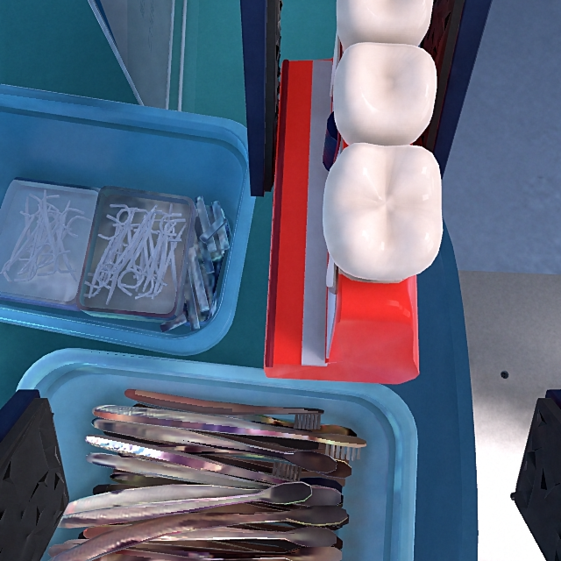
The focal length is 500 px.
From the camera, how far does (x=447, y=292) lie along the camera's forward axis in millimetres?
409

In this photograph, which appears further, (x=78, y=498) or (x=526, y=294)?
(x=526, y=294)

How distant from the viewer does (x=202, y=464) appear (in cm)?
32.8

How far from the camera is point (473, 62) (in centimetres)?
11.7

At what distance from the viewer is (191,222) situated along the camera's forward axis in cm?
39.3

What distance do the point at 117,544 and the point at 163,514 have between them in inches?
1.21

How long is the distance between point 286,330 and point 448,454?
0.330 meters

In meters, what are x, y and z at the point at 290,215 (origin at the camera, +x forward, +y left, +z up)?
(0.129, -0.003, 0.017)

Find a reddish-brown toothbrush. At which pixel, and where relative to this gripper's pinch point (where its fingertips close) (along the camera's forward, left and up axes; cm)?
(154, 400), offset (24.2, 8.7, -4.9)

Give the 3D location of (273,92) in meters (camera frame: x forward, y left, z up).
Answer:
(0.123, 0.002, 0.047)

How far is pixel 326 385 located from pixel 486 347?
594 mm

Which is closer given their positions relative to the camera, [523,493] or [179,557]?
[523,493]

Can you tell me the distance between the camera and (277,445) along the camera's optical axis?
0.368m

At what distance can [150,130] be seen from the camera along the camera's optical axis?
355 mm

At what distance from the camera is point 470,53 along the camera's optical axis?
11.6 centimetres

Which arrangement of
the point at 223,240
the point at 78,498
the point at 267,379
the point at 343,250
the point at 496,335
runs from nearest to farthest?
1. the point at 343,250
2. the point at 267,379
3. the point at 78,498
4. the point at 223,240
5. the point at 496,335

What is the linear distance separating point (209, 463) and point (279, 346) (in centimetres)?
23.9

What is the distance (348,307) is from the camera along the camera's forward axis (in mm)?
96
